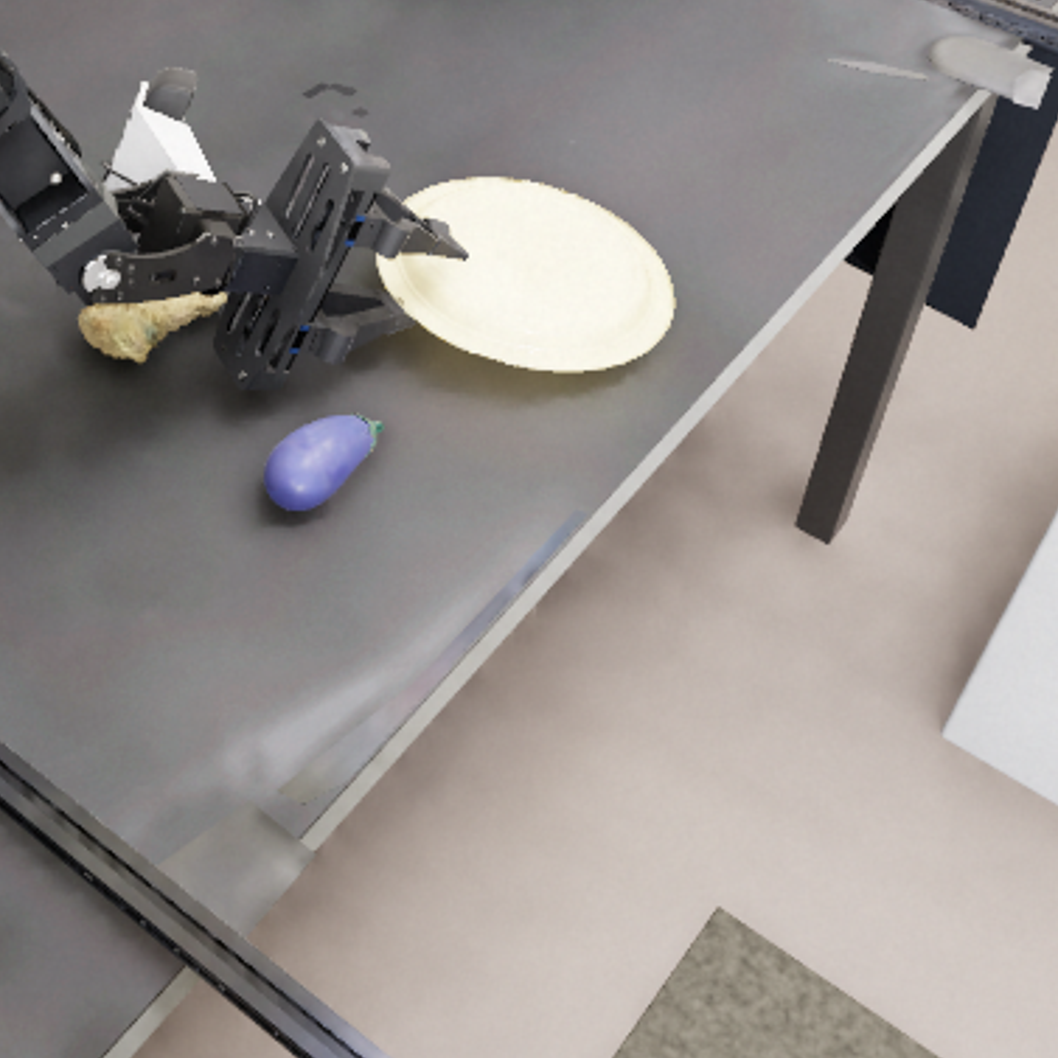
Prompt: Do you know how wide the purple eggplant is? Reply in plain English.
Response: To fit around the purple eggplant, the fingers should spread 0.037 m.

